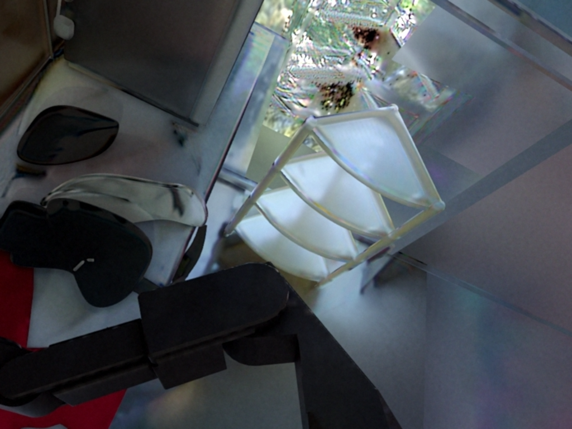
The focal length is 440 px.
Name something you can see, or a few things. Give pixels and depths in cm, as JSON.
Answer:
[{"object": "black bag", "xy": [117, 246], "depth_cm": 79.1}, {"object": "black pouch", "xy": [76, 138], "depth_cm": 87.2}, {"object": "white rack", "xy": [400, 175], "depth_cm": 134.3}]

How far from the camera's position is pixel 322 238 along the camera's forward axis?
1662 millimetres

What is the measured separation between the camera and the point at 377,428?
0.434 meters

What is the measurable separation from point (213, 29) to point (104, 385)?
0.641 meters

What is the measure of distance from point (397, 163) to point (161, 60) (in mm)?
765

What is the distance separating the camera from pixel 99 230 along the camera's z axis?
0.764 m

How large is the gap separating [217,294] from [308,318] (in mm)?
107

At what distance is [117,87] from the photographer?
1014mm

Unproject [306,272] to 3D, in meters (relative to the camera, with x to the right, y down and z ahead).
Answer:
(0.086, 0.241, 1.821)

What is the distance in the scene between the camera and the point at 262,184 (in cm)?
149.0

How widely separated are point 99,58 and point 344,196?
0.865 meters

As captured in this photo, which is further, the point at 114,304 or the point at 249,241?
the point at 249,241

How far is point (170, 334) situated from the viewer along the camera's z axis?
0.469m

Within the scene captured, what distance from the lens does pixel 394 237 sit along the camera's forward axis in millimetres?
1464

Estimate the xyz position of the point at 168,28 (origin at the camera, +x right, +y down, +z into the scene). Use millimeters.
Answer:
(-226, -358, 851)

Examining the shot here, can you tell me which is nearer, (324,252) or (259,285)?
(259,285)

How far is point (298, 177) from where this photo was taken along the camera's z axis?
145.5 centimetres

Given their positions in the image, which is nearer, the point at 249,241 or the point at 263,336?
the point at 263,336
